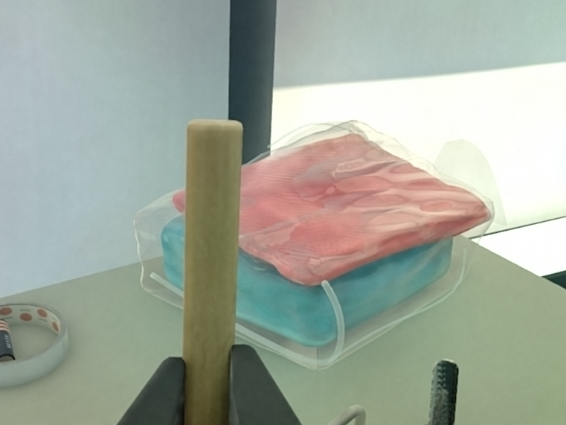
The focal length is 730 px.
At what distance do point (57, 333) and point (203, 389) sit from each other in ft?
1.613

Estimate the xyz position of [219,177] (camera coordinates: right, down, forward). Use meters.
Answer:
(-0.009, -0.005, 0.097)

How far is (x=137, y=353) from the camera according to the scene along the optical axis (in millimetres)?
546

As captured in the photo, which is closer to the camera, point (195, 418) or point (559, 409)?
point (195, 418)

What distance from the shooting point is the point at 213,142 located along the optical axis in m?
0.096

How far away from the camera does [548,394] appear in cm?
52.7

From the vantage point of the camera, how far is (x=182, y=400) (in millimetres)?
97

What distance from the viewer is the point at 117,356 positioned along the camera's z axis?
1.777 ft

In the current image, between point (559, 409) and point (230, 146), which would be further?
point (559, 409)

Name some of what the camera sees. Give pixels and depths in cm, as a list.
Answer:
- red cloth pack (281, 199): 57.2 cm
- package (419, 248): 54.1 cm
- metal utensil (444, 412): 26.8 cm
- aa battery (1, 325): 54.6 cm

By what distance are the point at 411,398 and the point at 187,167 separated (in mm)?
452

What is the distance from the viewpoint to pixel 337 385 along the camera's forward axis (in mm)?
524

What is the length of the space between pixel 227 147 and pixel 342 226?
0.440m

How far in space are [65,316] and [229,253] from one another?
52.1 centimetres

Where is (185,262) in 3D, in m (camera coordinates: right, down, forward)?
(-0.014, 0.007, 0.100)

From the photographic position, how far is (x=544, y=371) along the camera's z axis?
553 millimetres

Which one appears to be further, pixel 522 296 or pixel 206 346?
pixel 522 296

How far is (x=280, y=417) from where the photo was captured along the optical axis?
7.9 cm
